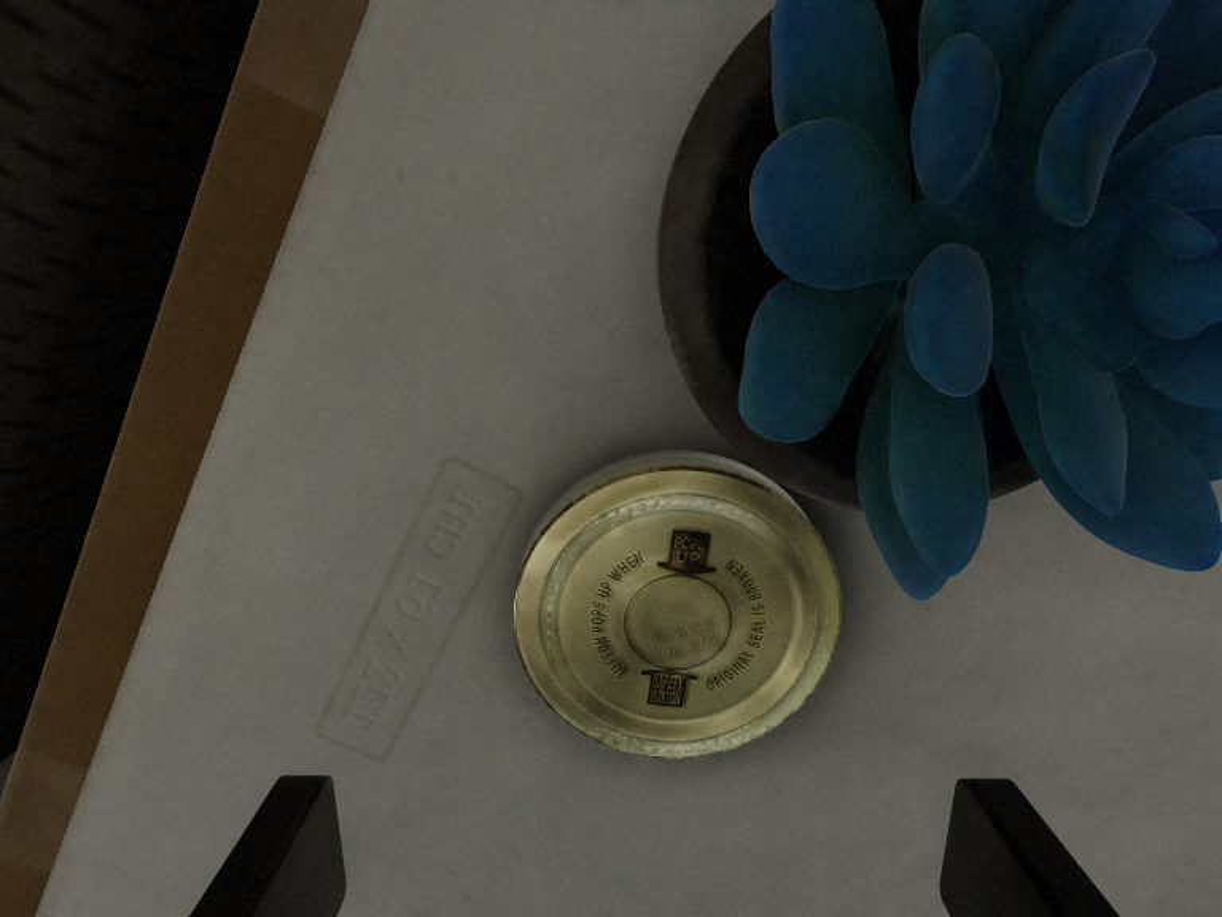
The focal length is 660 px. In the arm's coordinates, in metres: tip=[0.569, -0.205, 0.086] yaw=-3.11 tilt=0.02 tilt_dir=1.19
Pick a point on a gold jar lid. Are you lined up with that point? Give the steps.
Gold jar lid: at (683, 659)
Going straight down, the gripper lands at: (634, 662)
Gap right in the picture ≈ 0.010 m
Gap up in the picture ≈ 0.001 m
Picture right, in the arm's axes = (cos(yaw), sin(yaw)) = (cos(-3.11), sin(-3.11)) = (-1.000, -0.032)
Picture up, in the arm's axes = (-sin(yaw), cos(yaw)) = (0.032, -1.000)
Move = gap right · picture right + gap up · picture up = 0.010 · (-1.000, -0.032) + 0.001 · (0.032, -1.000) = (-0.010, -0.001) m
Target = tip + move = (0.569, -0.205) + (-0.010, -0.001) = (0.559, -0.206) m
Distance to move = √((-0.010)² + (-0.001)²) = 0.010 m
Lined up (within 0.02 m)? 0.010 < 0.02, so yes
